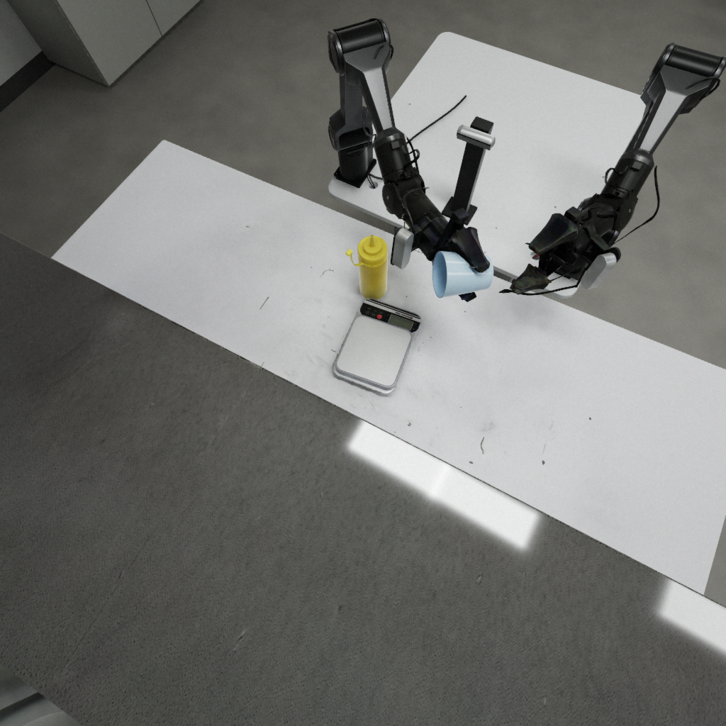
Operator: Work out how far the light blue cup at pixel (x=455, y=278) is from the camera's viewpoint.
A) 31.1 centimeters
B) 14.4 centimeters
C) 66.8 centimeters
D) 6.7 centimeters
Robot: C
Operator: Tell me the distance from the camera to the surface at (x=478, y=107).
A) 64.6 centimeters
B) 122.8 centimeters
C) 33.9 centimeters
Robot: B
Operator: how far the yellow squeeze bottle at pixel (x=368, y=279) from the silver electronic scale at pixel (x=377, y=321)
A) 9.4 centimeters
B) 5.1 centimeters
Robot: A
Operator: depth of the silver electronic scale at pixel (x=377, y=321)
A) 64.4 centimeters
B) 95.6 centimeters
Robot: B
